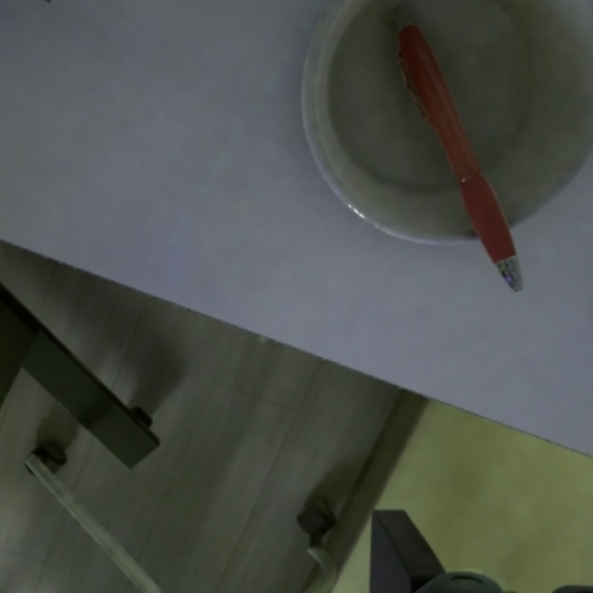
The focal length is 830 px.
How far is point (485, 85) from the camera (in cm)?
39.6
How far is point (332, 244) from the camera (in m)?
0.430
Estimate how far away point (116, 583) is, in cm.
149.8
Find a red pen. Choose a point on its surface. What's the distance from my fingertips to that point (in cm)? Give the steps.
Where the fingertips would meet: at (183, 532), depth ~ 20.1 cm
Red pen: at (437, 112), depth ~ 36.4 cm
Ahead = object depth - fingertip depth = 36.4 - 20.1 = 16.3 cm
Right of the fingertips ~ 10.7 cm
Down from the fingertips ~ -14.5 cm
Straight-line distance = sqrt(ahead**2 + right**2 + down**2) = sqrt(16.3**2 + 10.7**2 + (-14.5)**2) = 24.3 cm
